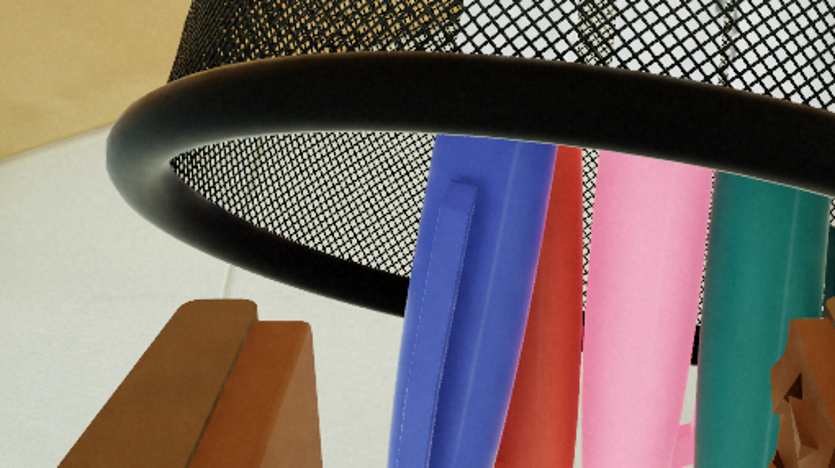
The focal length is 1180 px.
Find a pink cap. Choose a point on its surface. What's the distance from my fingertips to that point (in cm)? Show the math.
Where the fingertips would meet: pixel (541, 408), depth: about 6.7 cm
Pink cap: pixel (632, 328), depth: about 13.8 cm
Ahead = object depth - fingertip depth = 13.8 - 6.7 = 7.1 cm
Right of the fingertips: about 1.2 cm
Down from the fingertips: about 0.5 cm
Total distance = sqrt(ahead^2 + right^2 + down^2) = sqrt(7.1^2 + 1.2^2 + 0.5^2) = 7.2 cm
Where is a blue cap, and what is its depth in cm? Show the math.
Location: (442, 373)
Edge pixels: (401, 341), (518, 361)
Size in the image = sqrt((518 - 401)^2 + (361 - 341)^2) = 119 px
Real size: about 1.3 cm
Depth = focal length * real size / size in the image = 1180 * 1.3 / 119 = 12.9 cm
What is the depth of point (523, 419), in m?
0.144
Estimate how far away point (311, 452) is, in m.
0.065
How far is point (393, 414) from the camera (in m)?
0.133
